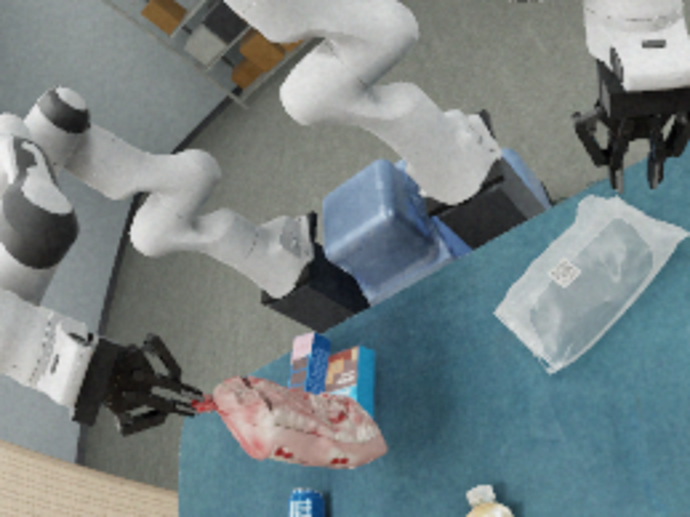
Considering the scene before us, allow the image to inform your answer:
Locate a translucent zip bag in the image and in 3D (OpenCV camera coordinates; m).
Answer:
(587, 262), at (0.326, 0.002, 0.659)

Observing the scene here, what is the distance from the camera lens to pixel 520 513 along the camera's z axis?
2.053 feet

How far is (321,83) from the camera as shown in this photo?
30.99 inches

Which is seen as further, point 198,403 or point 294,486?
point 294,486

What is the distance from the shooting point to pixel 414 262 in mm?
1196

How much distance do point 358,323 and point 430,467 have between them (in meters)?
0.348

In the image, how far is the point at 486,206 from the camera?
3.225ft

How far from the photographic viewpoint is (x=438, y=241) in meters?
1.172

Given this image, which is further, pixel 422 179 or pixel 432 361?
pixel 422 179

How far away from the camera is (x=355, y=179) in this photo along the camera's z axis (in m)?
1.225

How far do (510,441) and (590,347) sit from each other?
176mm

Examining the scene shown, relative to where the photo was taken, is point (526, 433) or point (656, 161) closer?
point (656, 161)

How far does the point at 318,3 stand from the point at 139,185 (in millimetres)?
508

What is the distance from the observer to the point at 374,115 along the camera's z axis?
2.741 feet

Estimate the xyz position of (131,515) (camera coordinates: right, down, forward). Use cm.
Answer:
(-73.8, 82.8, 152.1)

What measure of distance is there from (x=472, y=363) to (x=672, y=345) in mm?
316

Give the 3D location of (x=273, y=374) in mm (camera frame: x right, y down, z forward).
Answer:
(-164, 256, 1155)

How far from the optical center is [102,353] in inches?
19.33
